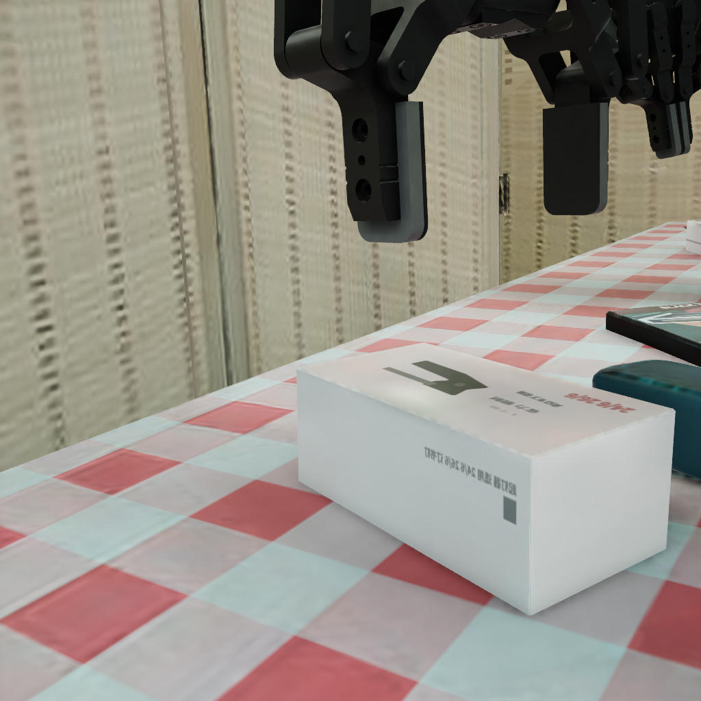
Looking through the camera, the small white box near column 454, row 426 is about 0.244 m away.
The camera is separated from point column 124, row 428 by 0.404 m.
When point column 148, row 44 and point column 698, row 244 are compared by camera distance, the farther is point column 698, row 244.
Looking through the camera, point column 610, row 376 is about 0.339 m away.
